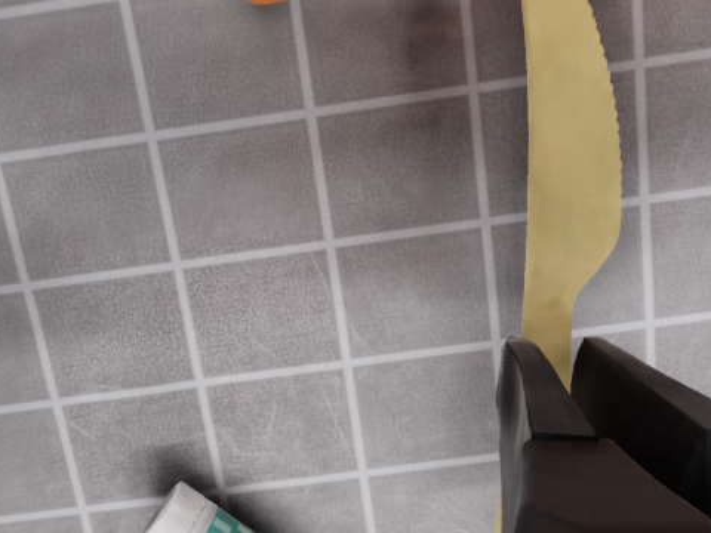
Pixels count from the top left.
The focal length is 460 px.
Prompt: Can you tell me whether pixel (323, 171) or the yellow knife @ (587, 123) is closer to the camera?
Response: yellow knife @ (587, 123)

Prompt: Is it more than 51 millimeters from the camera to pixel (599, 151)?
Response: Yep.

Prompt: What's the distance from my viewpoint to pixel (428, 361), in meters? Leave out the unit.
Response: 0.148

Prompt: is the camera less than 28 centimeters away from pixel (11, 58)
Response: Yep.

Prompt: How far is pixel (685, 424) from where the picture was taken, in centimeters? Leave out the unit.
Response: 7.5

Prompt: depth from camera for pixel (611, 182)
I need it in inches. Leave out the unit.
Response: 4.4

